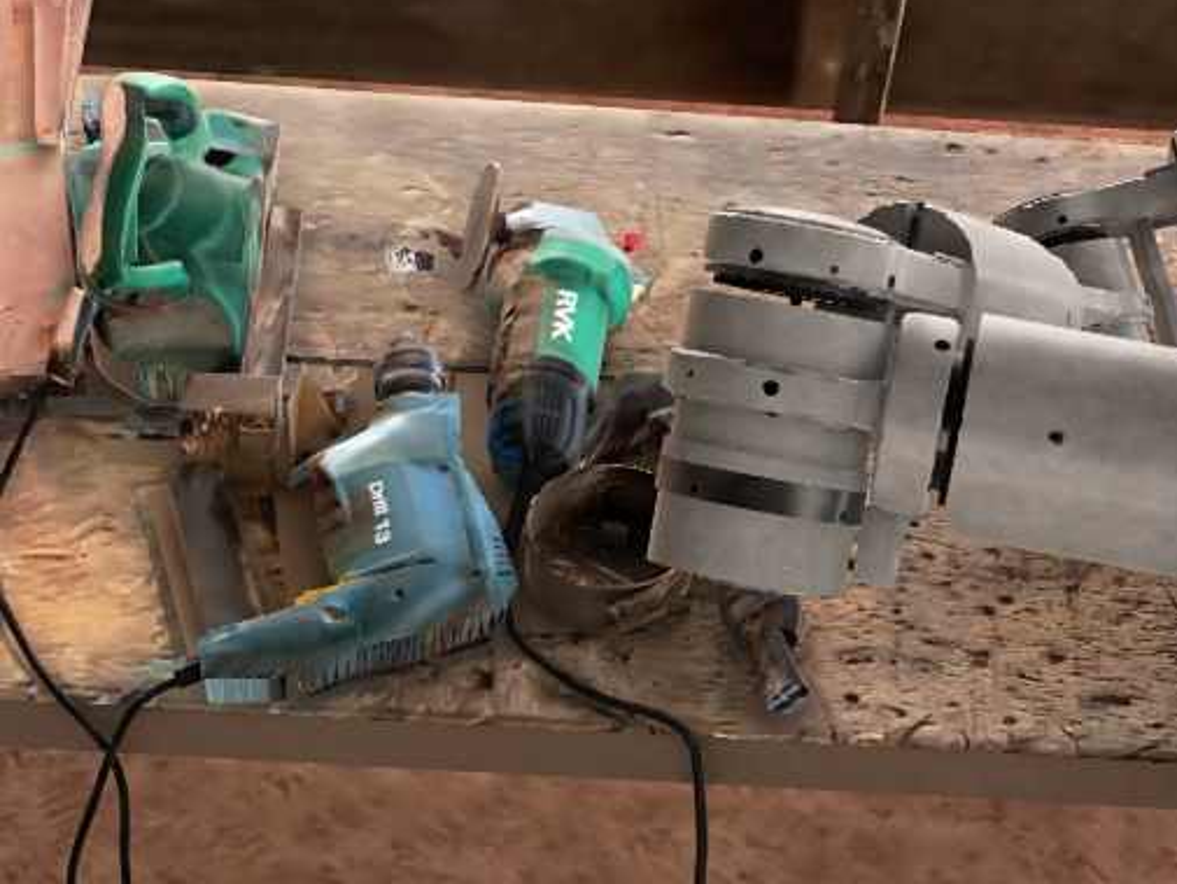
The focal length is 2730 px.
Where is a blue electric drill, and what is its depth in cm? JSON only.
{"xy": [392, 532], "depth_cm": 169.2}
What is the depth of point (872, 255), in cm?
111.1
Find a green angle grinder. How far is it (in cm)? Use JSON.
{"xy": [537, 390], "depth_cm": 178.0}
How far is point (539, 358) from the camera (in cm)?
179.5
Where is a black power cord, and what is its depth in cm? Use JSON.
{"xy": [698, 759], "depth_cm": 165.2}
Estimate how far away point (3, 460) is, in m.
1.79
